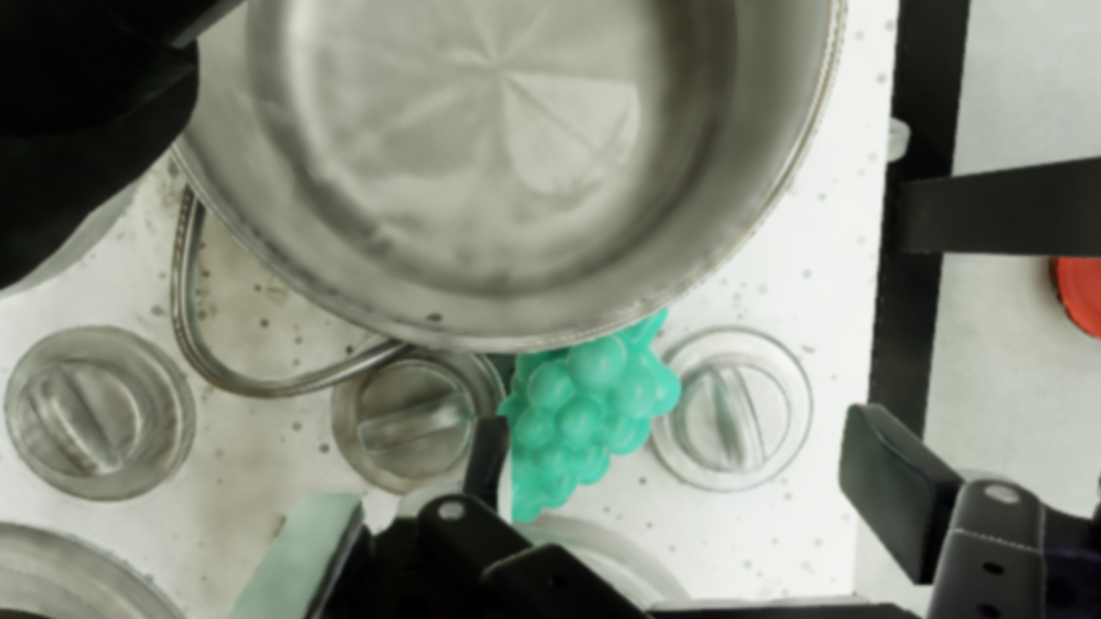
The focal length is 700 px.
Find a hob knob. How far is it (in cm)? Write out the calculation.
Position in the image: (718, 412)
Opposite edges: (709, 467), (753, 365)
Size in the image = sqrt((753 - 709)**2 + (467 - 365)**2) = 111 px
Physical size ~ 3.4 cm
Depth = focal length * physical size / size in the image = 700 * 3.4 / 111 = 21.4 cm
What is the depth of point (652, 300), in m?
0.135
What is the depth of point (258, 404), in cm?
21.5
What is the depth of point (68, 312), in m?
0.207
